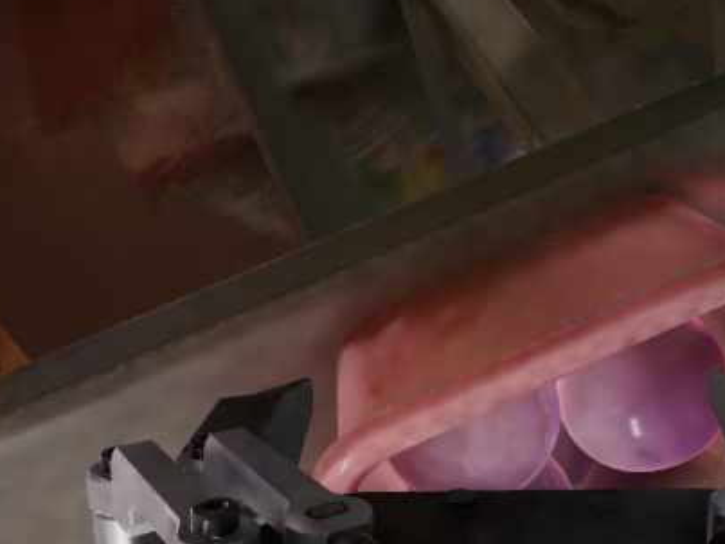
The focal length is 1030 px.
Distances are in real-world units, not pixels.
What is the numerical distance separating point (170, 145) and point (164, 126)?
0.052ft

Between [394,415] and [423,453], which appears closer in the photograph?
[394,415]

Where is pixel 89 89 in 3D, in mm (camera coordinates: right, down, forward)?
(-185, -125, 733)

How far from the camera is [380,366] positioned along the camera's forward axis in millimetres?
380

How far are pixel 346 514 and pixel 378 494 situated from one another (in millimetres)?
20

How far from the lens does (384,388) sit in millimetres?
369

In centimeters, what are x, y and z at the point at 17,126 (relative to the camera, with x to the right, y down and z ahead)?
(-23.0, -9.7, 72.5)

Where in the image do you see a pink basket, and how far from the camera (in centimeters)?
(439, 370), 36.6 centimeters

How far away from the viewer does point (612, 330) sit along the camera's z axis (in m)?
0.34

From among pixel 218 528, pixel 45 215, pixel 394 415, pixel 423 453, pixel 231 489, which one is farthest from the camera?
pixel 45 215

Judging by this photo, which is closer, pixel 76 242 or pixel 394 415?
pixel 394 415

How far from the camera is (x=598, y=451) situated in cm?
42.6

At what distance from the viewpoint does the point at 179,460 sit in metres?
0.17

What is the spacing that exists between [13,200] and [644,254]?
0.52 metres

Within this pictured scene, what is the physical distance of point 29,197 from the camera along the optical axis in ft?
2.49

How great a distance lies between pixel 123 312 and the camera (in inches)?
33.53

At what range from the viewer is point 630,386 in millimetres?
407

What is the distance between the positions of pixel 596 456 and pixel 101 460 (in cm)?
30.8
